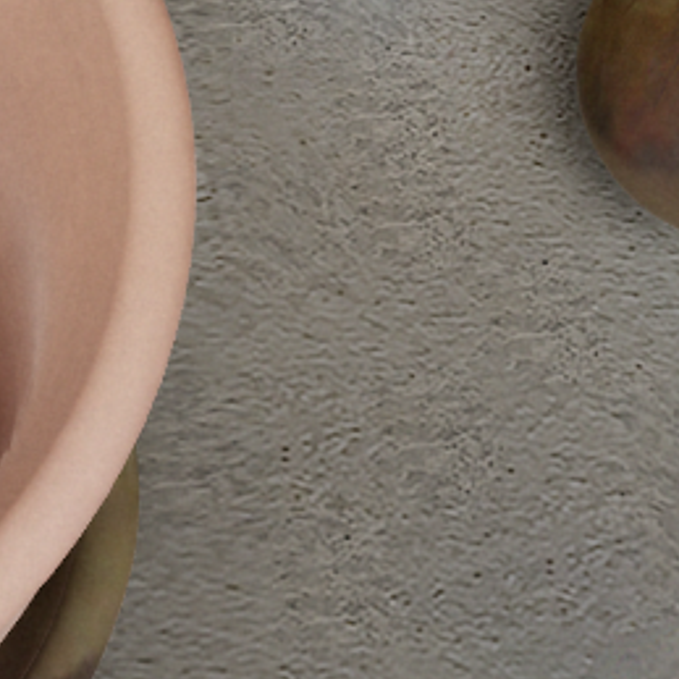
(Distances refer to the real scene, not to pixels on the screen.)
The segment joining pixel <622, 541> and pixel <599, 407> has a length of 6.3 centimeters.
From the lens, pixel <79, 190> is about 35.6 centimeters away.
The estimated depth of pixel <360, 142> from the camera is 84.1 centimeters.
The straight-line distance between pixel <360, 142> and pixel <289, 583> is 21.9 centimeters.
The distance between the lens and pixel <426, 538> is 78.1 centimeters.
The actual distance between pixel <79, 190> and pixel <536, 575> is close to 47.2 centimeters.
